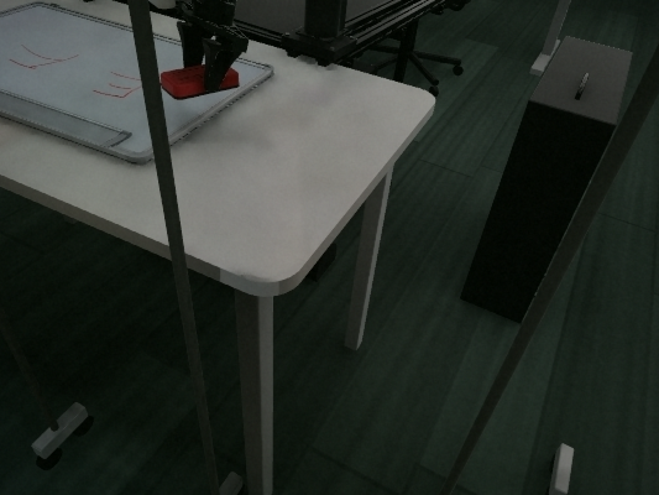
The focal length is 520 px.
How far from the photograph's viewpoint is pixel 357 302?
134.3 centimetres

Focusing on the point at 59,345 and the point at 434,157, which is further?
the point at 434,157

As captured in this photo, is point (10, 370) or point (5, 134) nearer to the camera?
point (5, 134)

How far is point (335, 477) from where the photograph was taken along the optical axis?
1198mm

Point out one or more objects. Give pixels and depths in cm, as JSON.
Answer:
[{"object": "case", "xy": [552, 126], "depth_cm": 120.4}, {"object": "red eraser", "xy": [193, 77], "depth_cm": 77.8}]

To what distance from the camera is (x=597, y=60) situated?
143.2cm

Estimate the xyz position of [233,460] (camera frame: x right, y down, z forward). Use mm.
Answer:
(-221, 491, 1211)

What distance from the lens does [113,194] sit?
70.3 centimetres

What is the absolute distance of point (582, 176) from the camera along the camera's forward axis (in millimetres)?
1234

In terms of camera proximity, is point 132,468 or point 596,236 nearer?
point 132,468

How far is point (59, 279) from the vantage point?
5.229 ft

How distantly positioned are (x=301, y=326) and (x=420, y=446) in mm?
474

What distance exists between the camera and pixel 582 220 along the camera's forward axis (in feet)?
1.458

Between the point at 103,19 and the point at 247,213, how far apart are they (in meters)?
0.718

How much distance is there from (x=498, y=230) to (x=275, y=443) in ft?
2.662

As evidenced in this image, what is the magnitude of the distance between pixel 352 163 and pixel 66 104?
0.470 meters

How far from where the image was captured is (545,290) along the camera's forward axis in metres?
0.503

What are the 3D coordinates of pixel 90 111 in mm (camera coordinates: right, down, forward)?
(-377, -214, 840)
